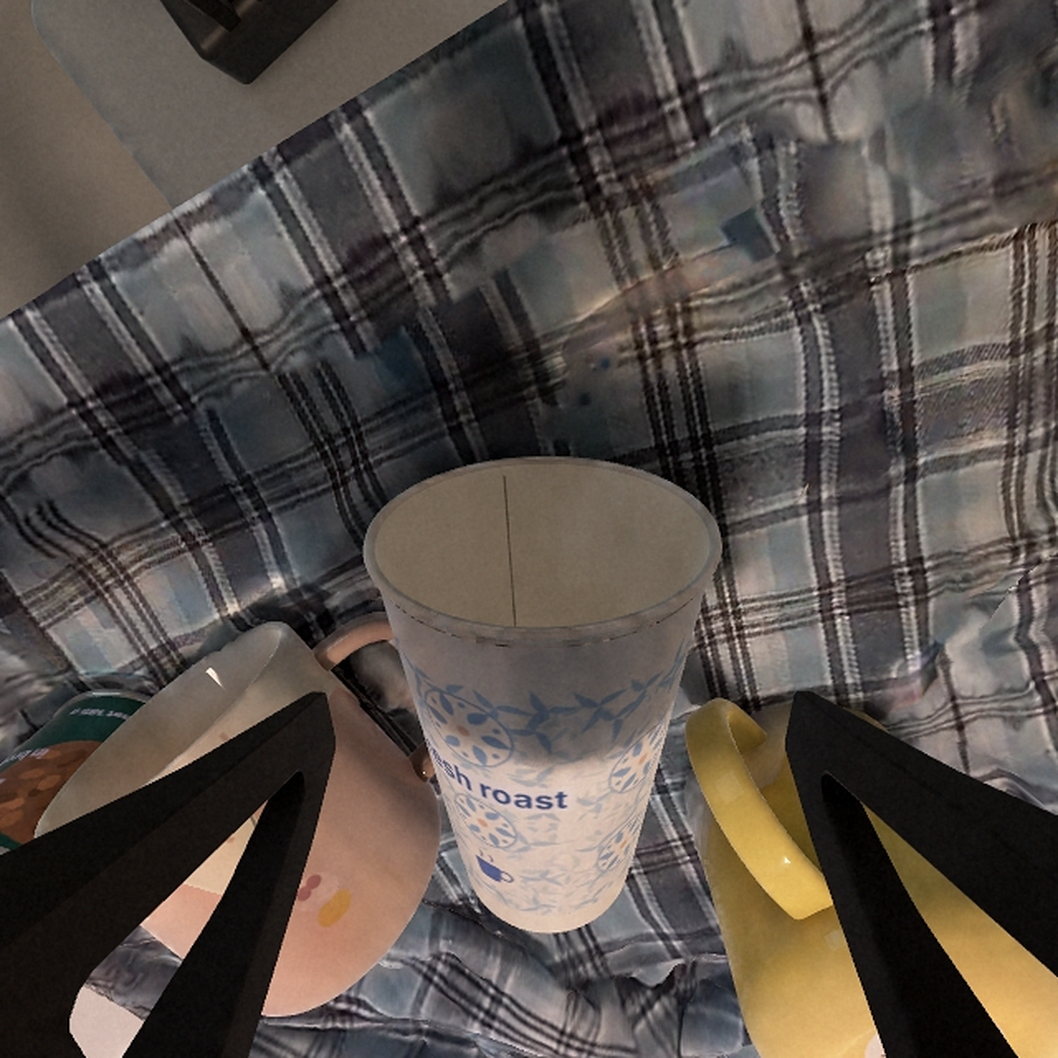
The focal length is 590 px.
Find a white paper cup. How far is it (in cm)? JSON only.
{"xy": [524, 584], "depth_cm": 20.5}
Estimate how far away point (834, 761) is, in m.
0.095
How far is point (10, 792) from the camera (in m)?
0.188
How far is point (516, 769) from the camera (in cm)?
14.0
